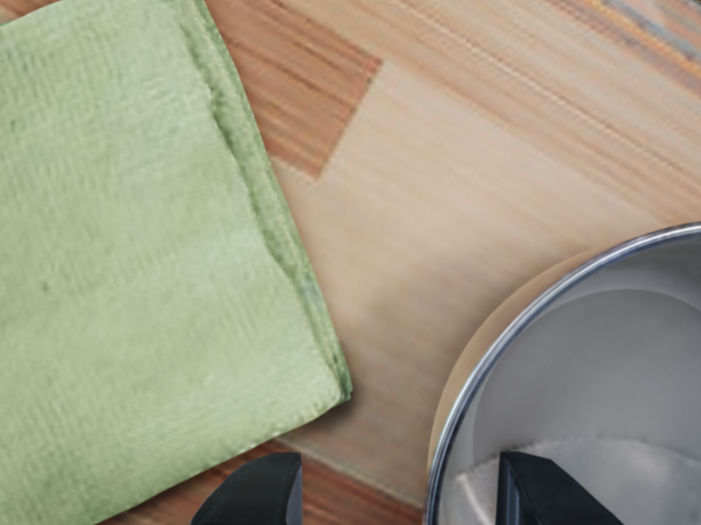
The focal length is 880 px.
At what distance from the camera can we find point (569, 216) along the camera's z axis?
0.702 feet

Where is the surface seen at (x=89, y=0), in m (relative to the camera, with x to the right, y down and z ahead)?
(-0.054, -0.055, 0.187)

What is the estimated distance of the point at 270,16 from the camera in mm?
197

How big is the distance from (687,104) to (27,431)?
6.78 inches

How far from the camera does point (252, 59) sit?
0.198 m

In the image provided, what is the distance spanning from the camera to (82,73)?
7.44 inches

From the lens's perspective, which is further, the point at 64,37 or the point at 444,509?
the point at 444,509

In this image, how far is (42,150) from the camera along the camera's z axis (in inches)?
7.49

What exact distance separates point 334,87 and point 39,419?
0.099 metres

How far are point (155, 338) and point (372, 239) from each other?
0.179 ft

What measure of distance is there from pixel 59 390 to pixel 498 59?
0.410 ft

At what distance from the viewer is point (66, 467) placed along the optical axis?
0.659 feet

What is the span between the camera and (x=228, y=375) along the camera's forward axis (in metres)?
0.203

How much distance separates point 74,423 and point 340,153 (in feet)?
0.280

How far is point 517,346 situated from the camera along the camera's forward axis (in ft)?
0.709

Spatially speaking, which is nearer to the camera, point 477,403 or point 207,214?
point 207,214

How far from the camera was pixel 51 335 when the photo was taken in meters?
0.196

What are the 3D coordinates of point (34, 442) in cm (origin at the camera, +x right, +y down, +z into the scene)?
(-7.0, 4.0, 19.9)

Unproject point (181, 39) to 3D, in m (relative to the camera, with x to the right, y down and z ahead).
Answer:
(-0.036, -0.047, 0.189)

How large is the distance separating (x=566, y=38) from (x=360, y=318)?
82 millimetres
